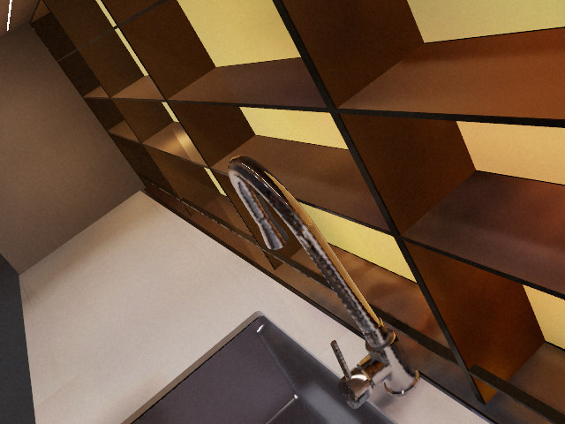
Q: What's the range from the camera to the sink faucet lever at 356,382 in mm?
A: 716 millimetres
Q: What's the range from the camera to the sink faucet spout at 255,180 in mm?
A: 644 millimetres
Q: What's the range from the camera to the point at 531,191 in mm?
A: 519 millimetres
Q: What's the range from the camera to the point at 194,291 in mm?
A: 1296 millimetres
